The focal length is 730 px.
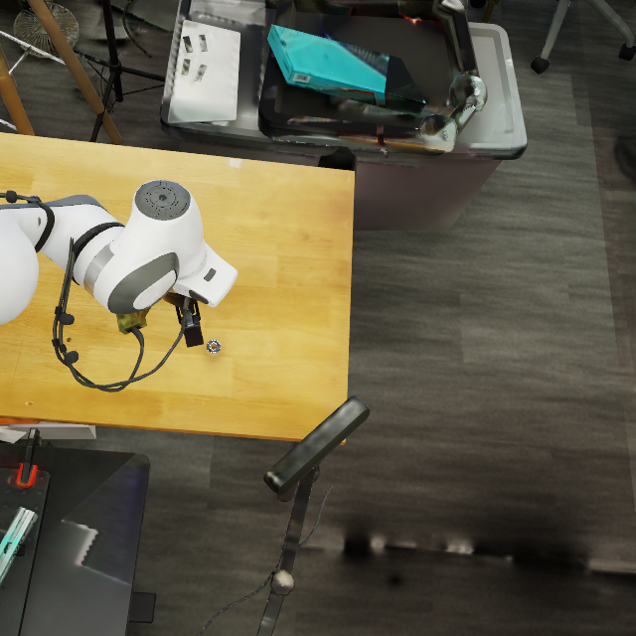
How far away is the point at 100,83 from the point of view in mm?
2560

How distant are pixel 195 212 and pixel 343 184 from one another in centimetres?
67.0

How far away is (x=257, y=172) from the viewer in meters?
1.545

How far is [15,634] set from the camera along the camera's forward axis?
1.149 meters

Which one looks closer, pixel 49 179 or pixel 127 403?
pixel 127 403

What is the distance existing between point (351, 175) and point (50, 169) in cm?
62.3

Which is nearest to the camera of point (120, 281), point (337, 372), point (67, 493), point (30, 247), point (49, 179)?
point (30, 247)

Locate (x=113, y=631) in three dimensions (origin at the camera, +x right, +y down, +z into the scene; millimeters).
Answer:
(-329, 505, 1178)

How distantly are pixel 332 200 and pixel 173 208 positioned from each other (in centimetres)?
66.9

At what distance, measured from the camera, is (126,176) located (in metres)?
1.504

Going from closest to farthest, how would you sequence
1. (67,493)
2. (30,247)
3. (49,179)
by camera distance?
1. (30,247)
2. (67,493)
3. (49,179)

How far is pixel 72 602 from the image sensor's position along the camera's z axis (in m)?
1.188

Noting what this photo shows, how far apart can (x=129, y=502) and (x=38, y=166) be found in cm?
71.1

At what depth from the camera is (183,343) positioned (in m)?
1.364

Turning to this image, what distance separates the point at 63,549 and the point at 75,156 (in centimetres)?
78.0

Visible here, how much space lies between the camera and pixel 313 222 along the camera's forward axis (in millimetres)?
1508

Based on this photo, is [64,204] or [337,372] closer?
[64,204]

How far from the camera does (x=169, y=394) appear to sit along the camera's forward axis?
1320 millimetres

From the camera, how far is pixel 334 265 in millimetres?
1470

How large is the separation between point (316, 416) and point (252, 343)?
7.28 inches

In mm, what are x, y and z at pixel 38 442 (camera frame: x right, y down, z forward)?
(-492, 219, 1284)

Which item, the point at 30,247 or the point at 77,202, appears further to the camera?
the point at 77,202

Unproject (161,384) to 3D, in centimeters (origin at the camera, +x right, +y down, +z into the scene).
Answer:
(-28.4, 12.0, 132.6)
